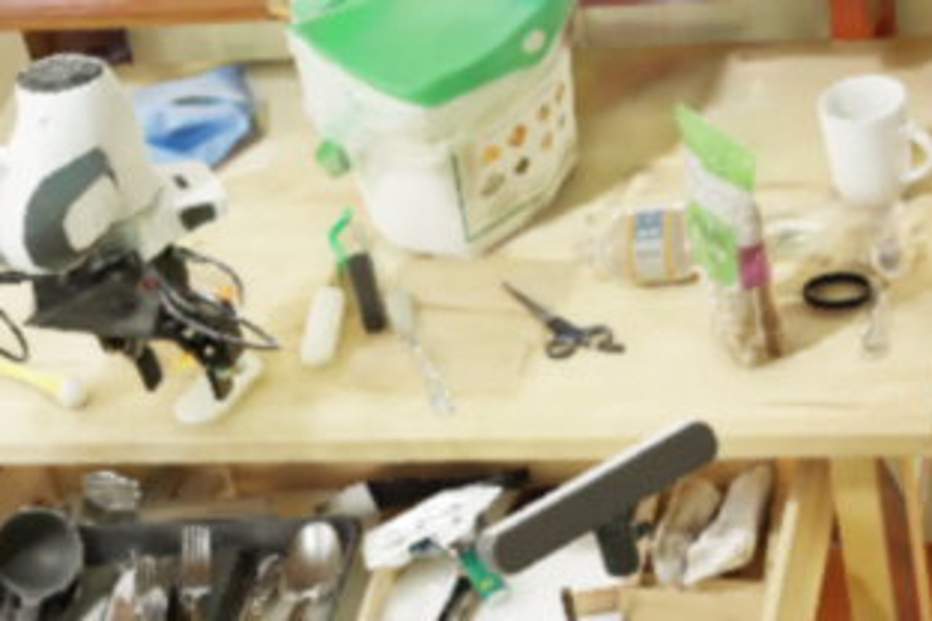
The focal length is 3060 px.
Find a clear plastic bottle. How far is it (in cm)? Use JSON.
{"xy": [637, 255], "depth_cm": 274.5}
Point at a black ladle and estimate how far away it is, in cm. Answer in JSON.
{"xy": [19, 562], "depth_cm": 280.8}
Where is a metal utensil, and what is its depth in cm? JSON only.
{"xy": [440, 407], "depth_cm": 267.5}
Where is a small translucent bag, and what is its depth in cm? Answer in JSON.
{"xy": [739, 509], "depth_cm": 275.4}
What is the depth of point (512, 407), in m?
2.665
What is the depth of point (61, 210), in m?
2.407
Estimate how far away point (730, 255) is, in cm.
260.2
